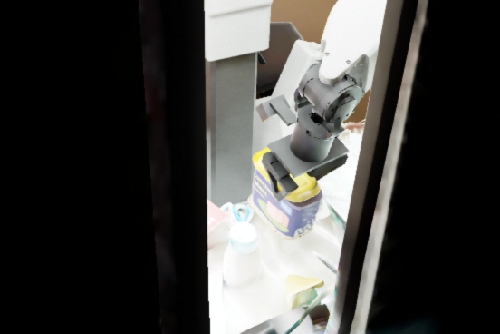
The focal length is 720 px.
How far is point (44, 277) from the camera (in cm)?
63.4
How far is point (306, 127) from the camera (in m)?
0.991
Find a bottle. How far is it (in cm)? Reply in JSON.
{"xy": [242, 268], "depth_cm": 110.8}
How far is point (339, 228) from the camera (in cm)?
113.1
